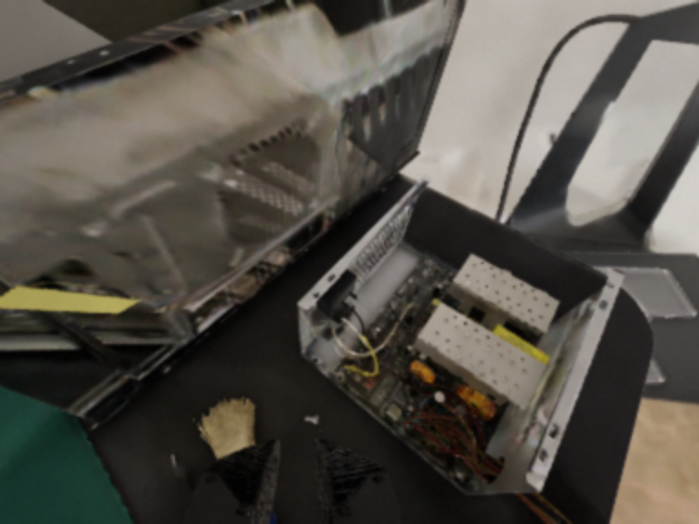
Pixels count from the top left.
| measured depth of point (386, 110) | 11.7in |
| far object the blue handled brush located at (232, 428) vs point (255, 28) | the blue handled brush located at (232, 428) |
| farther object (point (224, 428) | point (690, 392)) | point (690, 392) |
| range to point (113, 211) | 5.4in |
